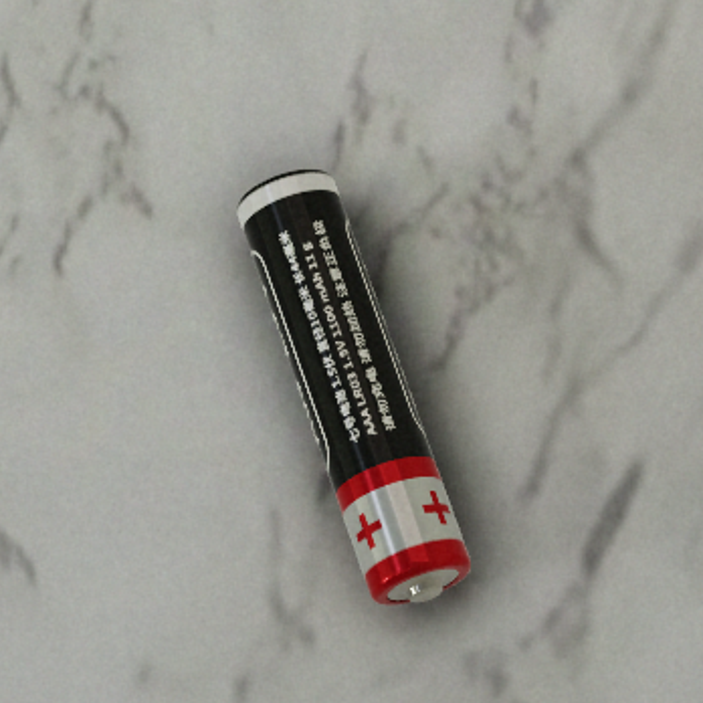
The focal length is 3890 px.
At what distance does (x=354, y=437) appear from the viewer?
0.38m

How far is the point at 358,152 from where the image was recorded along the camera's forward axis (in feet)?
1.30

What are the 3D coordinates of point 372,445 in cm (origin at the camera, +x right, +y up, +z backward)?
(0.2, -0.9, -37.4)

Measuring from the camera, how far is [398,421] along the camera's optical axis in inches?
14.78

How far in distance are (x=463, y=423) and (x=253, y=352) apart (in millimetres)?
23

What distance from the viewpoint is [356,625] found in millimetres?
379

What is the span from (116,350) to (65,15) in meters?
0.04

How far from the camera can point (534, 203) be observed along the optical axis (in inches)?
15.40

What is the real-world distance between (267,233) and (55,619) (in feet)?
0.14

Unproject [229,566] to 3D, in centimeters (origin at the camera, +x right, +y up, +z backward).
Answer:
(-1.2, -2.1, -38.3)

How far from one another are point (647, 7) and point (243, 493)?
6.5cm

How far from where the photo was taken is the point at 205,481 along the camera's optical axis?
1.266 ft

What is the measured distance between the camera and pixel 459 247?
1.281 ft

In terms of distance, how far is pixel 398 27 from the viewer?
0.40m
